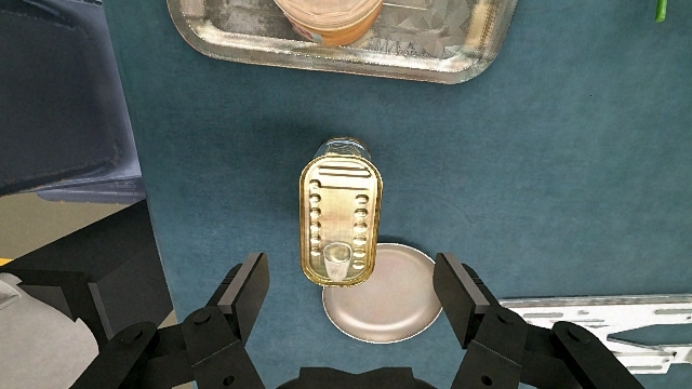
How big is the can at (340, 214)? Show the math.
Actual span ≈ 12.3 cm
Endpoints: (340, 136), (340, 287)
Span in pixels = 287 - 136 = 151 px
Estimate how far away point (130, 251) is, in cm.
36.3
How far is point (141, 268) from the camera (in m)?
0.367
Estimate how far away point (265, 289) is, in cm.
12.5
